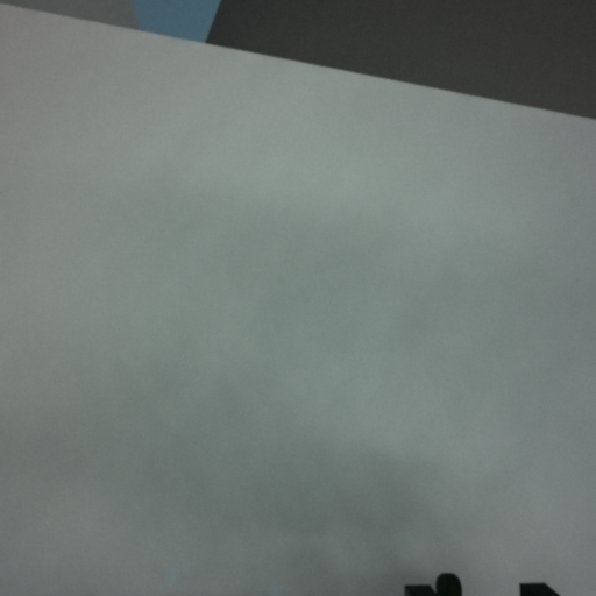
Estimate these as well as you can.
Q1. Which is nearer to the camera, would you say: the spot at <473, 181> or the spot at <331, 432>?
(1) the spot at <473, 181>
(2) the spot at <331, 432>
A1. (2)

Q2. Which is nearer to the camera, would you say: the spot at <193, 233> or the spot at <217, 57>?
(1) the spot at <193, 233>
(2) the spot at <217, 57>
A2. (1)

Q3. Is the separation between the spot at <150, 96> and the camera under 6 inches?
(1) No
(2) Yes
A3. (1)

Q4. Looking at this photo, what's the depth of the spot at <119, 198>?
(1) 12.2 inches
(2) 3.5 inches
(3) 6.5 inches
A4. (1)

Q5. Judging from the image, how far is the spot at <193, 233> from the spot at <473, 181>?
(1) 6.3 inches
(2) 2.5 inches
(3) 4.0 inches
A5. (1)

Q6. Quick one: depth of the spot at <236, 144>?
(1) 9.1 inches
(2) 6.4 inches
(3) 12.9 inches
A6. (3)

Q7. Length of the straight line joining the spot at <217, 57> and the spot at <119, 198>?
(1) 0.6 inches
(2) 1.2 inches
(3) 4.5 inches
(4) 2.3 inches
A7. (3)

